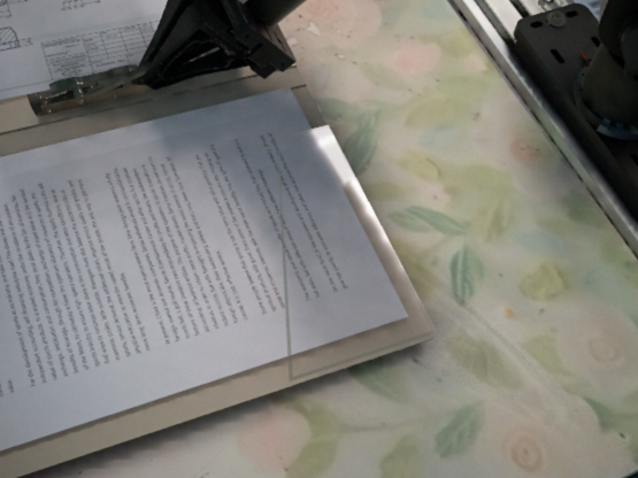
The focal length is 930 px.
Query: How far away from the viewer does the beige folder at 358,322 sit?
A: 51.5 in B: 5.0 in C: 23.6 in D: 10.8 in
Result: C
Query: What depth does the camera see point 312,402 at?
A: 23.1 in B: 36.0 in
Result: A
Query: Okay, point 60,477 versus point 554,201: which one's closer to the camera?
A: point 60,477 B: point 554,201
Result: A
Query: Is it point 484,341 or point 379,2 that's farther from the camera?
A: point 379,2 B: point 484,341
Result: A
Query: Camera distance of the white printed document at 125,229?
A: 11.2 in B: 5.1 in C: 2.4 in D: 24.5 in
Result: D
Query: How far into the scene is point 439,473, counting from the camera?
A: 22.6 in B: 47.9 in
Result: A
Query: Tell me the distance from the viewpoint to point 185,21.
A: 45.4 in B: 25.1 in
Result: B
